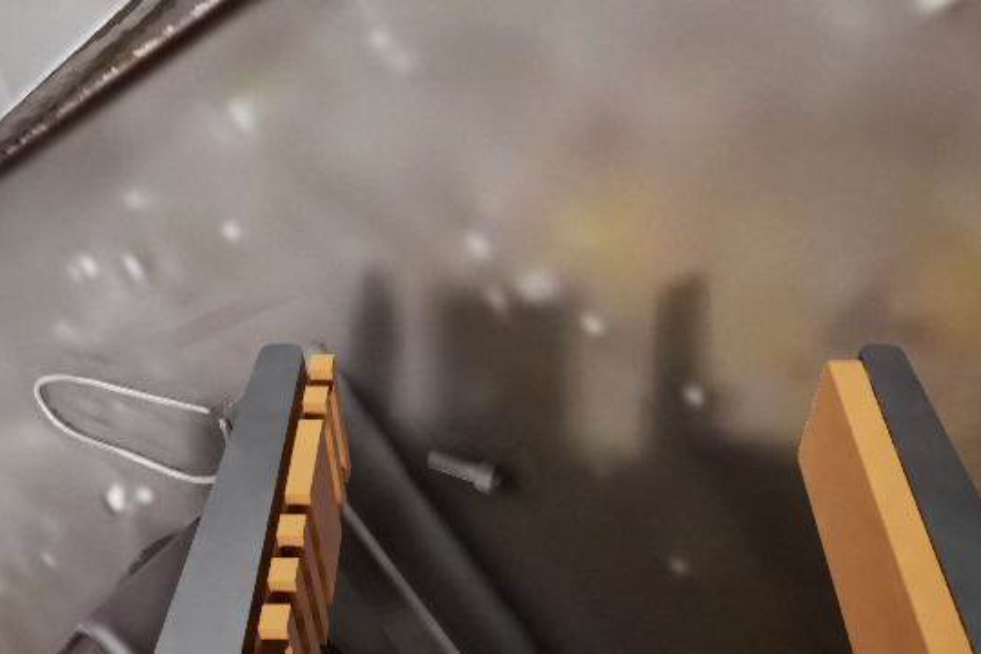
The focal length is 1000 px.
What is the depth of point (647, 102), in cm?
16.1
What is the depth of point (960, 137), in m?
0.144
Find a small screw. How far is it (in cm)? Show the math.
Position in the image: (489, 473)
Edges: (427, 456), (502, 481)
Span in the image = √((502 − 427)² + (481 − 456)²) = 79 px
Real span ≈ 1.7 cm
Distance = focal length × real span ÷ span in the image = 1000 × 1.7 ÷ 79 = 21.5 cm
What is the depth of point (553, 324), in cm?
18.7
